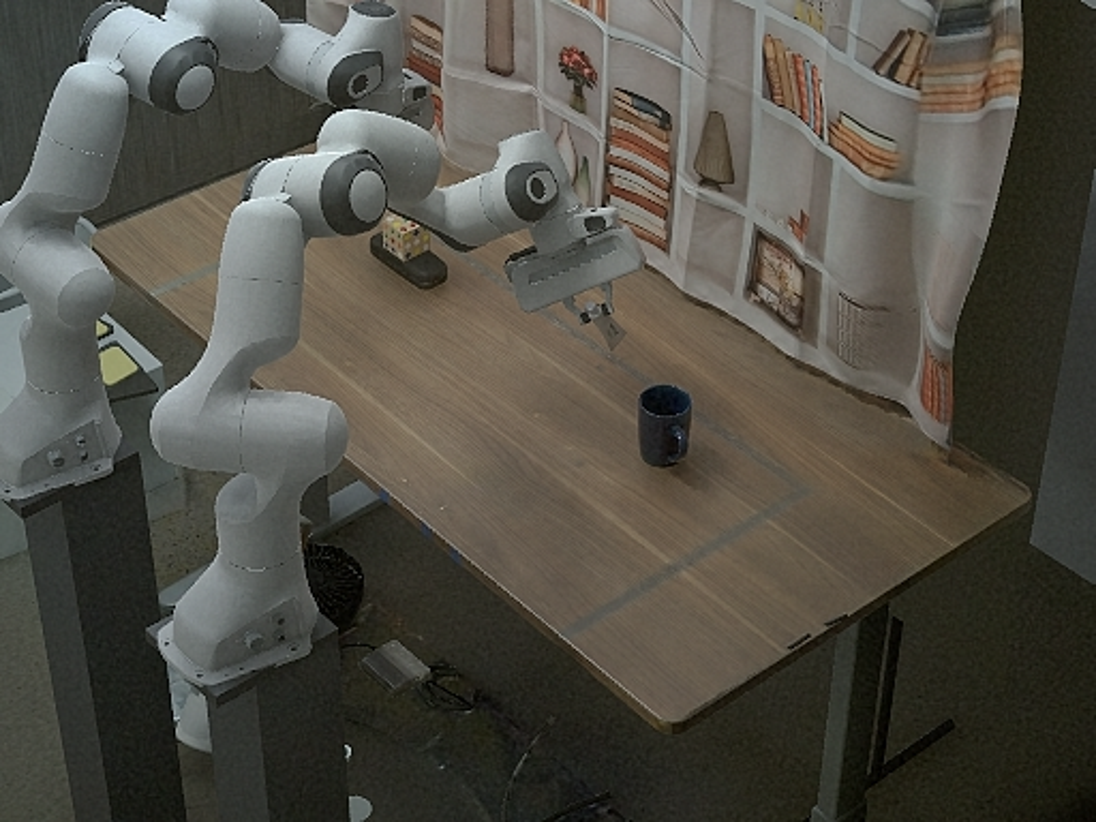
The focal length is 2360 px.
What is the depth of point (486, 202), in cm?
339.2
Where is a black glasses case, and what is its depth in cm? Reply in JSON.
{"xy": [431, 275], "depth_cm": 388.5}
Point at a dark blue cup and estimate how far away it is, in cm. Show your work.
Location: (671, 439)
Endpoints: (664, 385), (664, 468)
Size in pixels = 468 - 385 = 83 px
Real size ~ 12.5 cm
Depth = focal length * real size / size in pixels = 2360 * 12.5 / 83 = 355.4 cm
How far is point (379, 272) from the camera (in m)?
3.94
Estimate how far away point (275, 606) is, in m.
3.17
